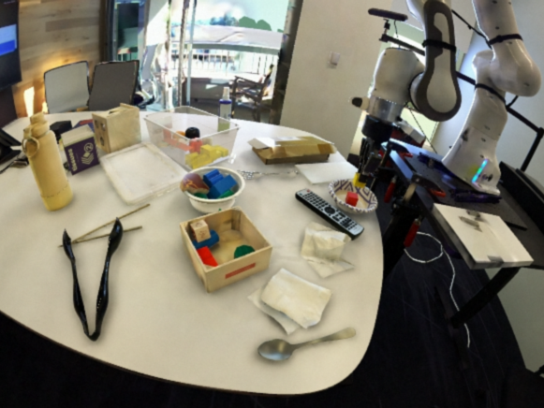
(1) From this photo, how wide is the paper towel at pixel column 299, row 301 (cm)? Roughly is fine.
Solution: about 11cm
(2) Okay, the paper towel at pixel column 299, row 301 versus the clear bin at pixel column 174, row 142: which one's closer to the camera?
Solution: the paper towel
(3) Tell me how far into the scene the wooden shape sorter sits, measured from the camera. Use cm. Roughly is fine.
Solution: about 71cm
